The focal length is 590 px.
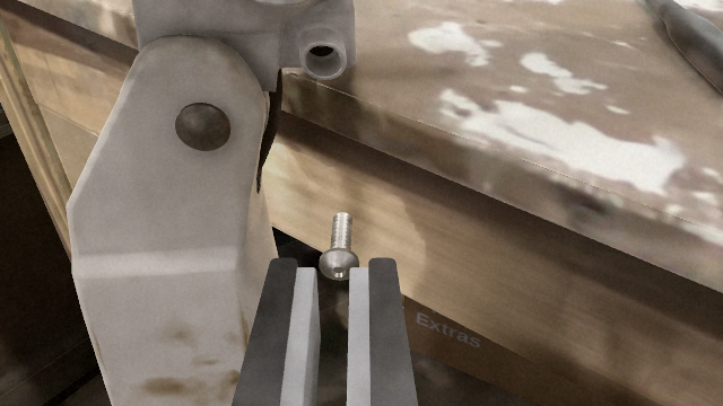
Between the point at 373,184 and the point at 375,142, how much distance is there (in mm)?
62

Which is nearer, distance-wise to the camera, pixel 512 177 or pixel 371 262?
pixel 371 262

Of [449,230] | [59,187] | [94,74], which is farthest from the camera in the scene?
[59,187]

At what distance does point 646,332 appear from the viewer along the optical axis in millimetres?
219

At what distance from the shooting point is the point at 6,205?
2.465 ft

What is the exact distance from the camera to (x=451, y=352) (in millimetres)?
1051

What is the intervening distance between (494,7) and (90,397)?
1031 millimetres

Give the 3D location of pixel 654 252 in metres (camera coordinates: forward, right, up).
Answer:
(0.162, 0.081, -0.014)

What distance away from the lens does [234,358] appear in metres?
0.212

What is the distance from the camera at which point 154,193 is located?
169 mm

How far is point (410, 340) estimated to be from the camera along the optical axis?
1089 millimetres

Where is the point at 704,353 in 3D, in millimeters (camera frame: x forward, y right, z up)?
(209, 122, -54)

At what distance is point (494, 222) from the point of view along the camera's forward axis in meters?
0.235

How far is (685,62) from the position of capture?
0.717 ft

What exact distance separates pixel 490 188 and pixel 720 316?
92 mm

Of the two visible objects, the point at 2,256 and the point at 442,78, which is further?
the point at 2,256

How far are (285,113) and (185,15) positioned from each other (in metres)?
0.128

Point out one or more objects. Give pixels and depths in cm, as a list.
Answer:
- small silver screw (337,265): 9.5 cm
